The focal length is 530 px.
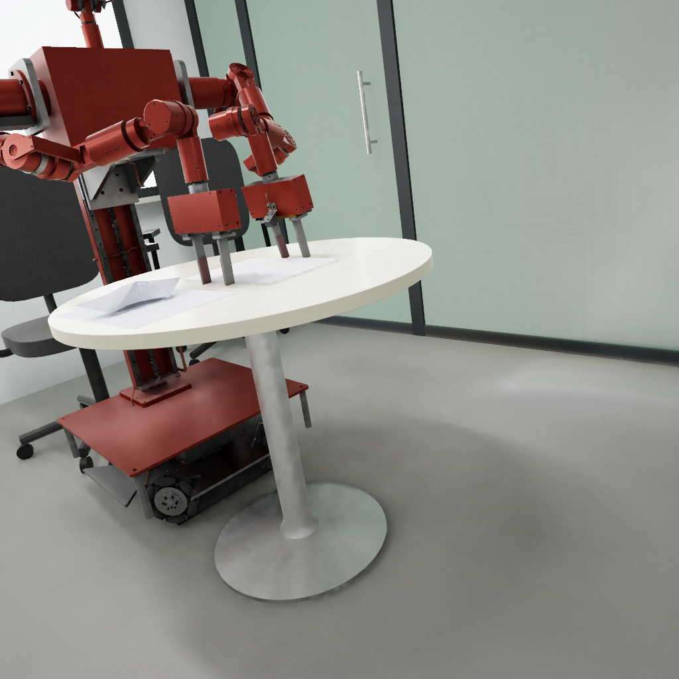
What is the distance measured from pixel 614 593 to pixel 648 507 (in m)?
0.308

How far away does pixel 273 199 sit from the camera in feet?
3.791

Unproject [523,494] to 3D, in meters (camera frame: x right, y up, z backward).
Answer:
(0.478, -0.404, -1.382)

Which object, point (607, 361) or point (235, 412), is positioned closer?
point (235, 412)

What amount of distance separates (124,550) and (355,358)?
4.488 feet

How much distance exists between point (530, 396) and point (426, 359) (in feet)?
1.885

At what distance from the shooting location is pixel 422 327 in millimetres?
2665

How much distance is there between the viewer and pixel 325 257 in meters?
1.193

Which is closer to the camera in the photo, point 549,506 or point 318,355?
point 549,506

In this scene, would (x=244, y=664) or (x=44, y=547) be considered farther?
(x=44, y=547)

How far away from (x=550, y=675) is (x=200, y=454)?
102.8 centimetres

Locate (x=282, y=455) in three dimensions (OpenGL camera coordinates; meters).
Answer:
(-0.135, -0.271, -1.248)

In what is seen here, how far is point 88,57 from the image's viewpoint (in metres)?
1.202

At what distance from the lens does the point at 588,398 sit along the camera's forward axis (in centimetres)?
181.5

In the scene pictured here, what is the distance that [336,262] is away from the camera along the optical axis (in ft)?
3.639

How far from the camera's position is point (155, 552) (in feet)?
4.532

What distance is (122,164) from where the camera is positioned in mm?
1492
